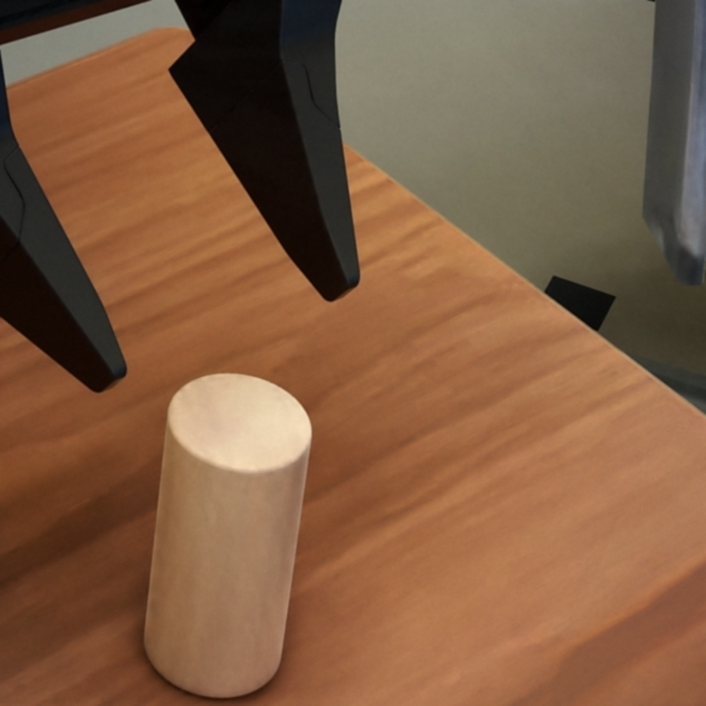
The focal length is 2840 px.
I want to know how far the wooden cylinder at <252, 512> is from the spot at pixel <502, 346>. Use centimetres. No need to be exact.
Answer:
15
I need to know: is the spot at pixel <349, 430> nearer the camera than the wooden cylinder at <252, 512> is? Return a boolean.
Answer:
false
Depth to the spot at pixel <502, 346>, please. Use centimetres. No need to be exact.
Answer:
74
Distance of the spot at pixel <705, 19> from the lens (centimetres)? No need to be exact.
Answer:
126
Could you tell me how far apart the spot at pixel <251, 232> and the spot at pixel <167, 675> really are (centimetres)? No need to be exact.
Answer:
17
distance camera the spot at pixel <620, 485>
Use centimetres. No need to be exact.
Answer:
71
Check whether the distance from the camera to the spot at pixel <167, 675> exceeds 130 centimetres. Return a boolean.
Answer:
false
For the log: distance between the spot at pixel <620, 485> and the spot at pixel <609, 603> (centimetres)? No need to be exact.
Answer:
4
